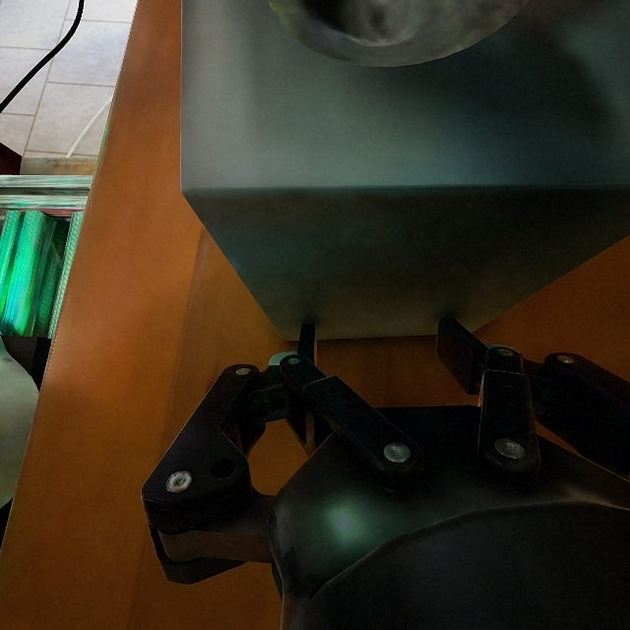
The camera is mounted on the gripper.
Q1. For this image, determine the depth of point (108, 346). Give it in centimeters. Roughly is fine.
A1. 20 centimeters.

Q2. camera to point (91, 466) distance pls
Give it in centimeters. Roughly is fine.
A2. 19 centimeters.

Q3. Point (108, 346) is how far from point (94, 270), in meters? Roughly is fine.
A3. 0.05 meters.

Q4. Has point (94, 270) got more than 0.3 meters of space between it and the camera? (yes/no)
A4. No.

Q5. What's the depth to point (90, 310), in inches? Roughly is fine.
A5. 8 inches.

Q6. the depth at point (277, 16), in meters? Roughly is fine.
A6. 0.07 meters.

